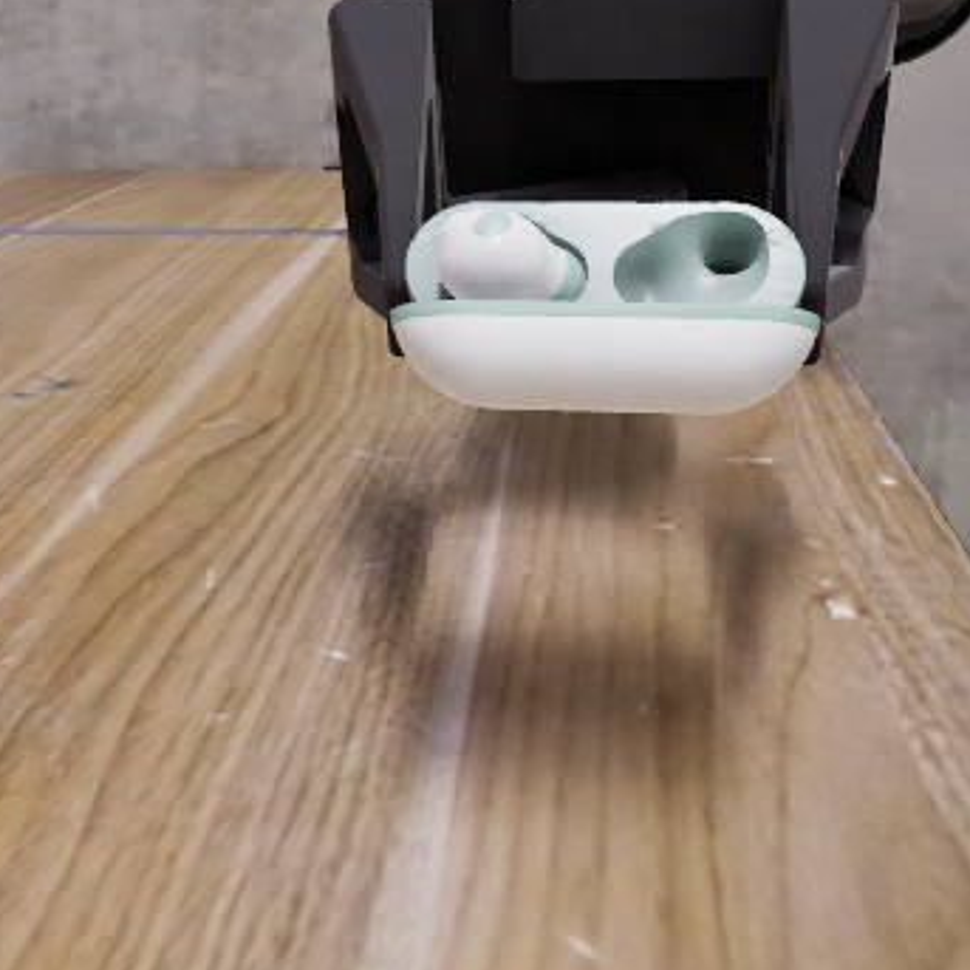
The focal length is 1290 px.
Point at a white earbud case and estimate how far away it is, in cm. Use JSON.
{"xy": [626, 343], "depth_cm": 17.3}
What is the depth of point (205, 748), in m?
0.23
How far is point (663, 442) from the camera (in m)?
0.37
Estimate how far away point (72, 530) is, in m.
0.32
